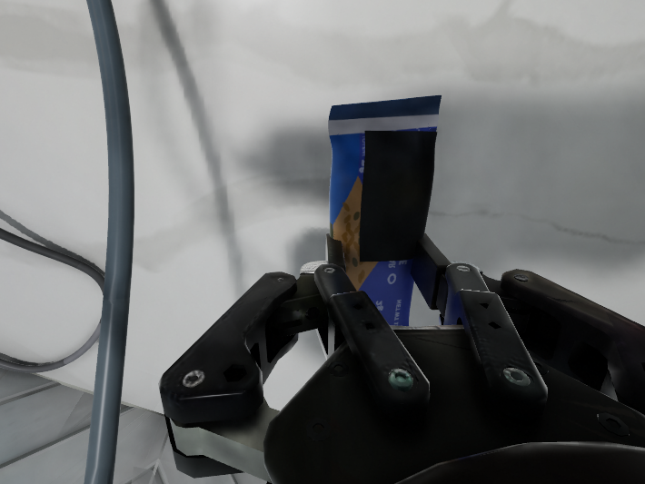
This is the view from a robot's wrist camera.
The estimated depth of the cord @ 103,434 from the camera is 11 centimeters.
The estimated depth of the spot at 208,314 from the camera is 27 centimeters.
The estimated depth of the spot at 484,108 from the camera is 19 centimeters.
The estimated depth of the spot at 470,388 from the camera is 8 centimeters.
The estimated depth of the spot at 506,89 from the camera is 19 centimeters.
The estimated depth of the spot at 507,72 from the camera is 18 centimeters.
